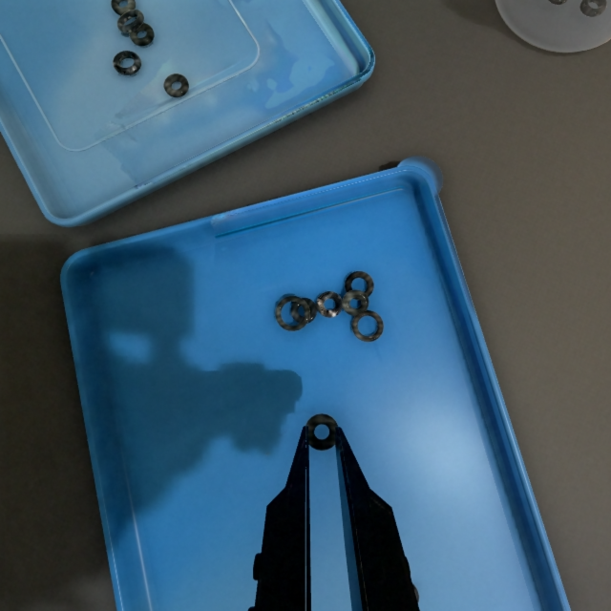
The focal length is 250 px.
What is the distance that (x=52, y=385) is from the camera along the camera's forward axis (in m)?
0.14

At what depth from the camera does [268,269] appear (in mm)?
144

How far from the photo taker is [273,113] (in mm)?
153

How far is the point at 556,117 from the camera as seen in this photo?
15.6 centimetres

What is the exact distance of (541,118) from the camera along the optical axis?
0.16 metres

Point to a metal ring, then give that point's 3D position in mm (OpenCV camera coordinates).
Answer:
[317,420], at (5, 48, 106)

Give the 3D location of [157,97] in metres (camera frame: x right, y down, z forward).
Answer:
(-0.090, -0.126, 0.154)

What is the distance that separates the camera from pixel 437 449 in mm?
136

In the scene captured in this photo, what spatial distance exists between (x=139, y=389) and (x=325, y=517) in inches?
4.70

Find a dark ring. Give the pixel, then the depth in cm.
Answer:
(368, 338), 13.8 cm

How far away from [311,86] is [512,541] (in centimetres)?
27.7

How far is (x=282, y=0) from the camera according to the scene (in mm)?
160

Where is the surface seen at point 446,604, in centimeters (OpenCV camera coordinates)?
(7.1, 15.2, 12.9)

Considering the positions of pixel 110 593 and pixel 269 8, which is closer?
pixel 110 593

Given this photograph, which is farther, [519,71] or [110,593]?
[519,71]

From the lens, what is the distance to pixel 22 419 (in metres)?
0.14

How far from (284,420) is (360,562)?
0.08m

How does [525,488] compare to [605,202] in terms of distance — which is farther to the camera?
[605,202]

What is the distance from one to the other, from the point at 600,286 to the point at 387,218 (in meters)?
0.13
